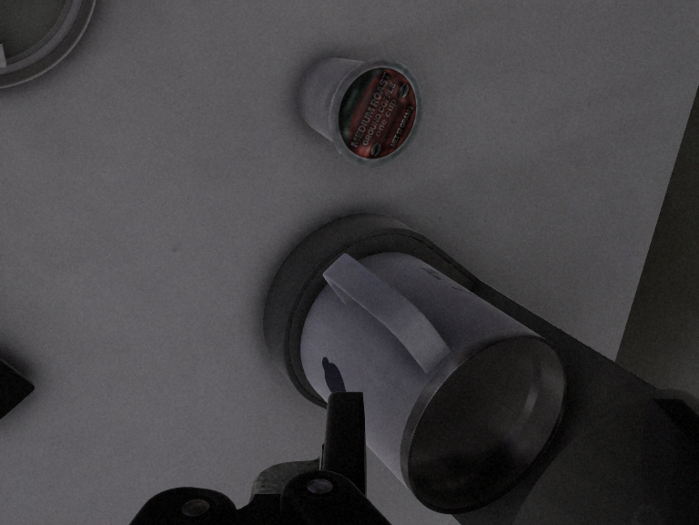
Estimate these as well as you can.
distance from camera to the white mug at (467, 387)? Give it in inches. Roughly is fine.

15 inches, roughly.

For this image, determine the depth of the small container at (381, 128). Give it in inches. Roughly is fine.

Looks like 13 inches.

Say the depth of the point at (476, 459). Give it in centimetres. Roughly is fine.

It's about 36 centimetres away.

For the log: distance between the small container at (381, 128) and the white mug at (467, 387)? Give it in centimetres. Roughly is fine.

About 14 centimetres, straight-line.

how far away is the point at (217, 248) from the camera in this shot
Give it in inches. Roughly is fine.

15 inches from the camera.

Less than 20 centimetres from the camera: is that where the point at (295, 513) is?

Yes

